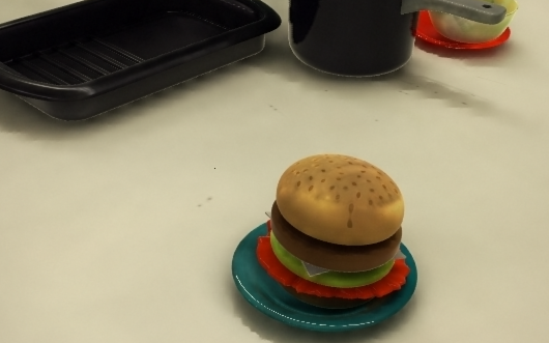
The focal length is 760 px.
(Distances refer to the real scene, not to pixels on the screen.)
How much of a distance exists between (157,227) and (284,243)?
110 mm

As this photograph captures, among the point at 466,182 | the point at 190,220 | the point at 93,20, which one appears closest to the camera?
the point at 190,220

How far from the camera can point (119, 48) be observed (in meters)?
0.663

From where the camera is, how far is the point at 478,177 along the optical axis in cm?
50.7

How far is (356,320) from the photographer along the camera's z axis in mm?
371

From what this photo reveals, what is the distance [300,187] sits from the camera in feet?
1.203

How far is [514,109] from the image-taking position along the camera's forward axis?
592mm

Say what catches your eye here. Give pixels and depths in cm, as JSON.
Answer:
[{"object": "black baking tray", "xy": [135, 44], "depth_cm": 67.2}, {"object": "tomato slice", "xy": [292, 280], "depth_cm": 37.7}, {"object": "round sesame bun", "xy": [331, 197], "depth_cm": 35.9}]

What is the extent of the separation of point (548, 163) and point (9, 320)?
361mm

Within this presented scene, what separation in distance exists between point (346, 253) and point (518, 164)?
0.215 meters

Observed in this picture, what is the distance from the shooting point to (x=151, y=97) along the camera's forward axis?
59.3cm

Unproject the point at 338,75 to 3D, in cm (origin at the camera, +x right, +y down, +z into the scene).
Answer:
(5.3, -7.9, 63.1)

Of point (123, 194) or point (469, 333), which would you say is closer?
point (469, 333)

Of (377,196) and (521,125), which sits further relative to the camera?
(521,125)

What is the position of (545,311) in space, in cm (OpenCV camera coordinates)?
(14.3, 7.4, 39.7)

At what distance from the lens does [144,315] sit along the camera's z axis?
0.390 m

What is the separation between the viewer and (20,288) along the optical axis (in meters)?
0.406

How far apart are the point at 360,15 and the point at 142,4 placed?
22.7 cm
